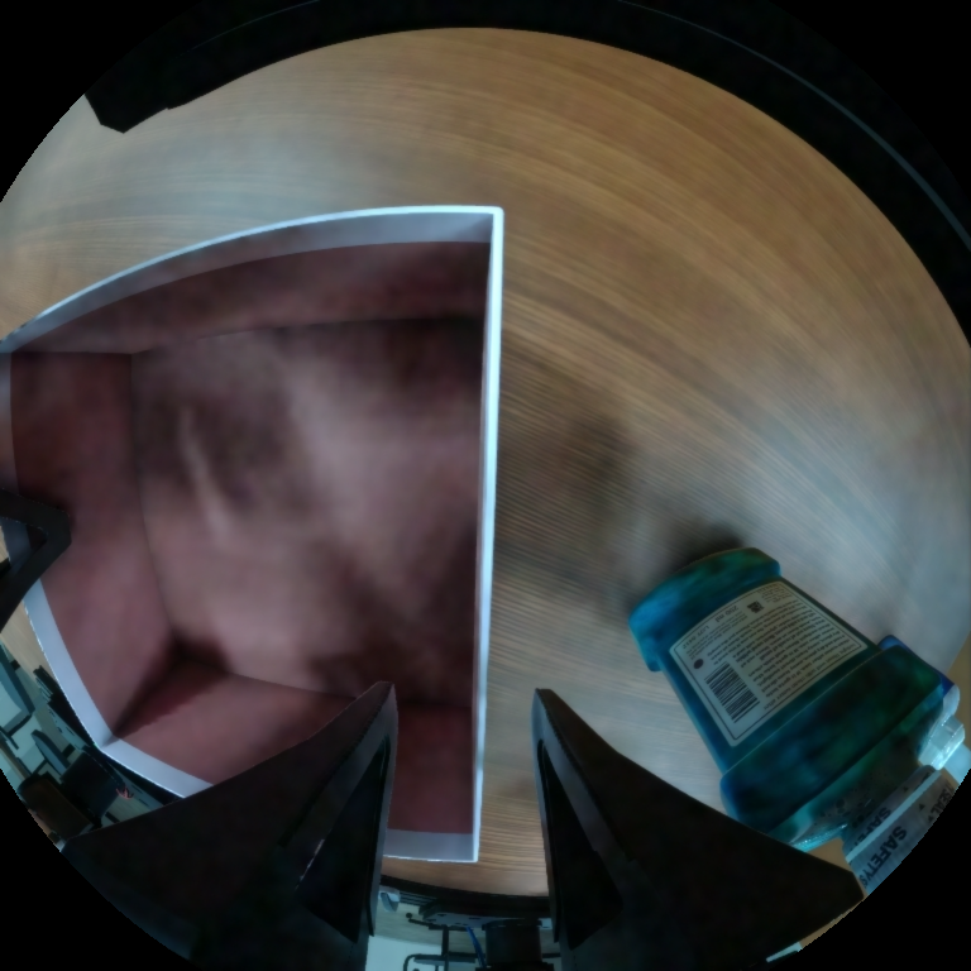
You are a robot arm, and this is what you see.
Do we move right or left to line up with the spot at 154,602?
left
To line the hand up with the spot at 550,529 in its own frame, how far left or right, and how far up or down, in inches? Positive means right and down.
[1.2, -0.7]
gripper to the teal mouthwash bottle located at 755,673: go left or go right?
right
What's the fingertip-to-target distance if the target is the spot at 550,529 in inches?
3.5
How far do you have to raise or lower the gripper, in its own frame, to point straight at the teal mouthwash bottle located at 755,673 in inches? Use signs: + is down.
0.3
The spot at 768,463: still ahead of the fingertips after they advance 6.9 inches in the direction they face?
Nope
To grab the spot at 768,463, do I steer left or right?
right
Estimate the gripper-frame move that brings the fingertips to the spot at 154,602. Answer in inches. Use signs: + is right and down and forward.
[-7.3, 1.1, 2.7]
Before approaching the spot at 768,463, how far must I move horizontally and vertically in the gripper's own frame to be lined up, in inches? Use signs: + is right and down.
[5.6, -1.9]
